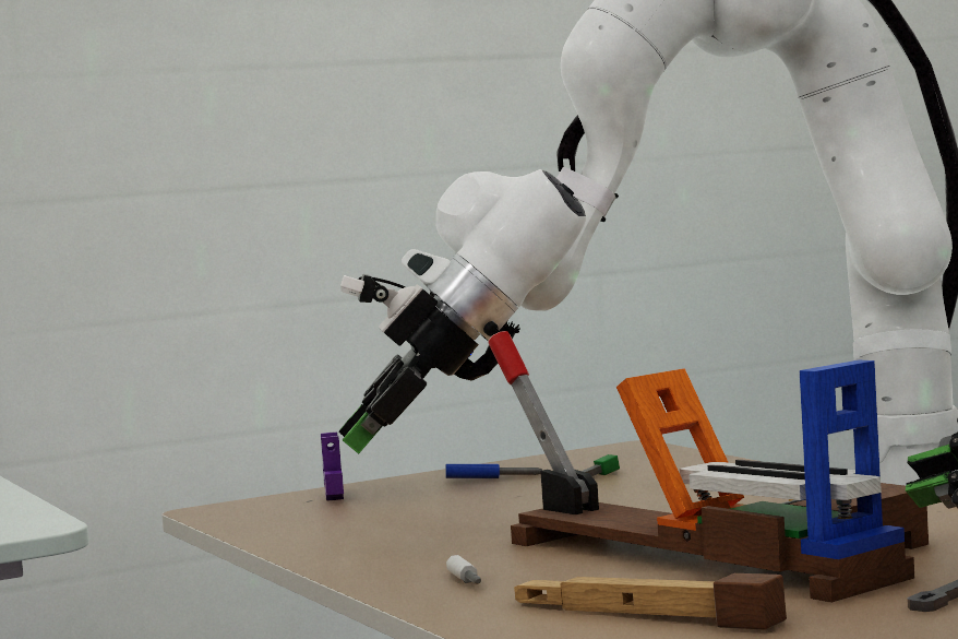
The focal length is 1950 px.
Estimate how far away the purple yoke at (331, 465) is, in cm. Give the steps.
True span: about 7.4 cm
Endpoints: (328, 432), (335, 500)
Span in the image = sqrt((335 - 328)^2 + (500 - 432)^2) = 68 px
Distance = focal length * true span / span in the image = 1950 * 7.4 / 68 = 212.2 cm
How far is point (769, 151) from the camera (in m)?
3.669
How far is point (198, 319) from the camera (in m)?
3.163
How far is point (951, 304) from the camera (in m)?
2.308
